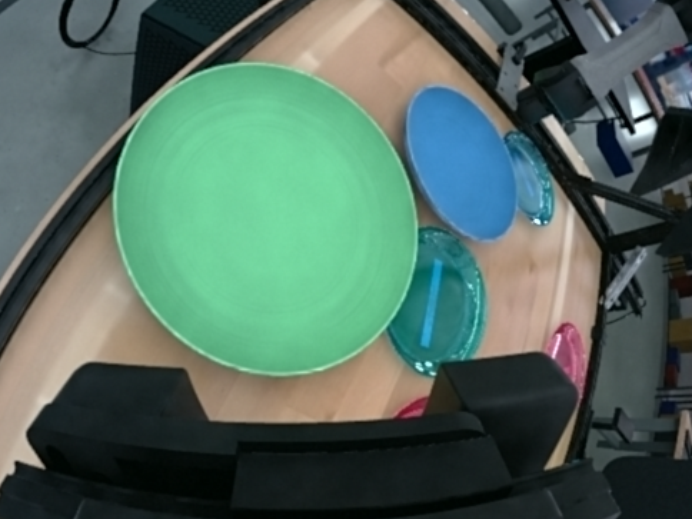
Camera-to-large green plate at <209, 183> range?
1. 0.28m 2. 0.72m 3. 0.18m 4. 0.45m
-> 1
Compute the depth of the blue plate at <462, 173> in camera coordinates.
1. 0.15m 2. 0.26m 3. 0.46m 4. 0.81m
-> 3
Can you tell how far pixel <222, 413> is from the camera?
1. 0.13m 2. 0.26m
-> 2
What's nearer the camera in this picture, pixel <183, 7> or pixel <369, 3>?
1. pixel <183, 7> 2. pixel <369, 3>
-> 2
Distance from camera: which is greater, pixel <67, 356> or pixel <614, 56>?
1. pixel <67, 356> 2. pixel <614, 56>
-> 2
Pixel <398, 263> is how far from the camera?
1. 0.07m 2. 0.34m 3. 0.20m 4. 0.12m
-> 2
